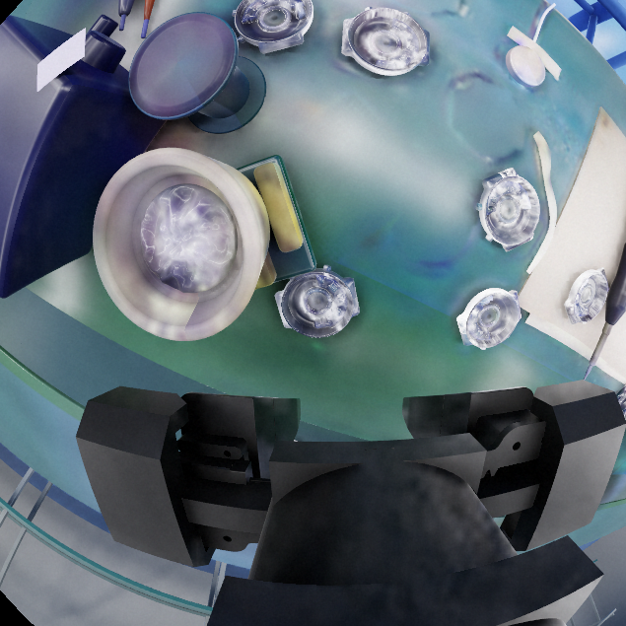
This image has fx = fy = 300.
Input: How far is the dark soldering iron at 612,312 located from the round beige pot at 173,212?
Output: Approx. 32.1cm
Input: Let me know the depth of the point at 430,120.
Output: Approx. 13.9cm
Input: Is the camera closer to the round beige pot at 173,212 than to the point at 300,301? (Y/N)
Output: Y
